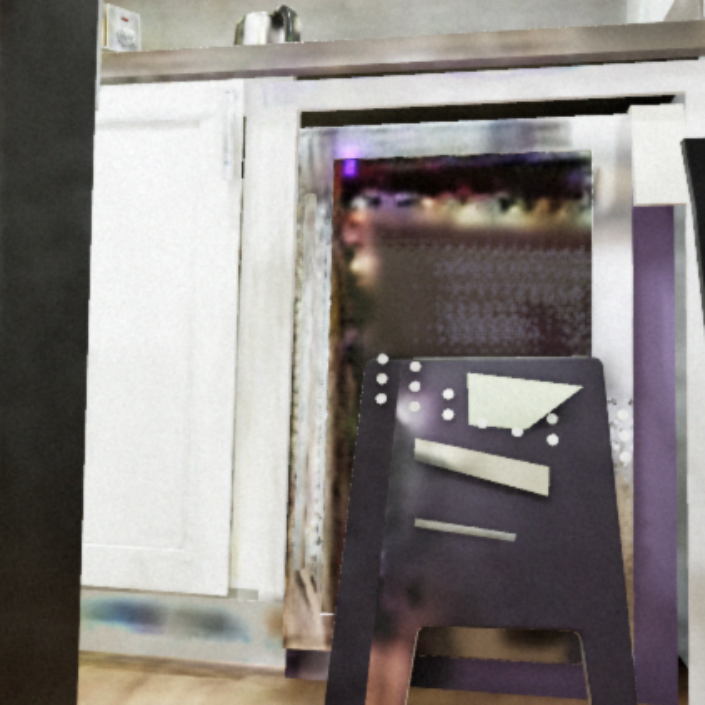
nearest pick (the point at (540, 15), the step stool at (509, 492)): The step stool at (509, 492).
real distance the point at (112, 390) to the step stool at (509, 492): 0.579 m.
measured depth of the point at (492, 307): 1.103 m.
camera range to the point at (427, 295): 1.113 m.
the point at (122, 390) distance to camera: 1.146 m.
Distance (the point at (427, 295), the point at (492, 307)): 0.091 m.
